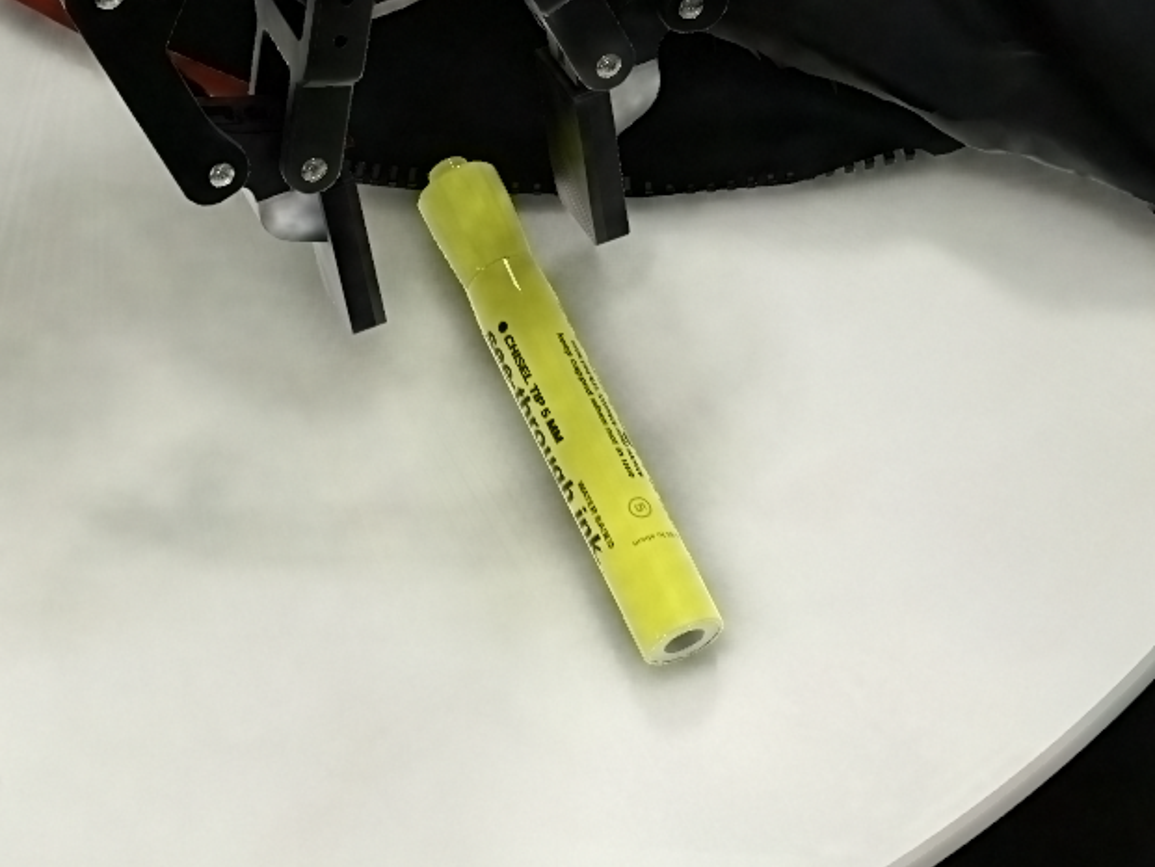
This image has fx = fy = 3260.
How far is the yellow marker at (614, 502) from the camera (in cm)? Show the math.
Physical span ≈ 9.2 cm
Endpoints: (494, 262), (690, 654)
Span in the image = sqrt((690 - 494)^2 + (654 - 262)^2) = 438 px
Distance from the camera = focal length * physical span / span in the image = 3260 * 9.2 / 438 = 68.5 cm
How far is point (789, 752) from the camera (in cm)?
64.5
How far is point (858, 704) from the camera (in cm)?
64.8
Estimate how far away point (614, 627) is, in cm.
65.9
